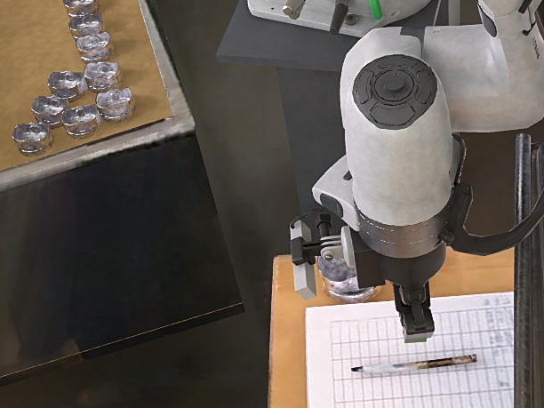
(1) Of the two, the piston located at x=123, y=108 and point x=489, y=320, which is closest to the camera? Reply in plain English.
Solution: The nearer one is point x=489, y=320.
(2) Of the two, the pen located at x=405, y=365 and point x=16, y=370, which is closest to the camera? Reply in plain English.
Solution: The nearer one is the pen located at x=405, y=365.
(3) Of the two, point x=138, y=340 and point x=14, y=115, which is closest to the camera? Reply in plain English.
Solution: The nearer one is point x=138, y=340.
(4) Of the two, point x=63, y=122 and point x=153, y=172, which is closest to the camera? Reply in plain English.
Solution: The nearer one is point x=153, y=172.
(5) Report the depth value at point x=449, y=124. In meters, please. Reply in plain English.
Solution: The depth is 0.84 meters.
(6) How much distance lies between the pen located at x=405, y=365 and the piston located at x=123, y=108, point to point, in meters? Reply in plain English.
Solution: About 1.13 meters apart.
(7) Checking: how far is point x=16, y=370 from point x=63, y=122, in meters? Reply in plain English.
Solution: I get 0.57 meters.
